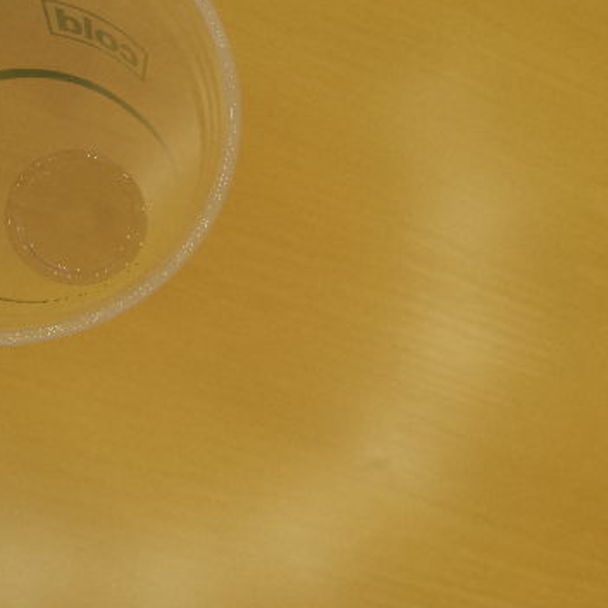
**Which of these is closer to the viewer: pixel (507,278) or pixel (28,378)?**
pixel (28,378)

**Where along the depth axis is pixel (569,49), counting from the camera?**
259 mm

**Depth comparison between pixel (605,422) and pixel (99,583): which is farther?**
pixel (605,422)

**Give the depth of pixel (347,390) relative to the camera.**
225 mm

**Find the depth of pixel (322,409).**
222 mm

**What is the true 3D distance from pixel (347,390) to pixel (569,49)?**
188 mm

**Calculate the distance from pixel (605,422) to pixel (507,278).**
79 mm

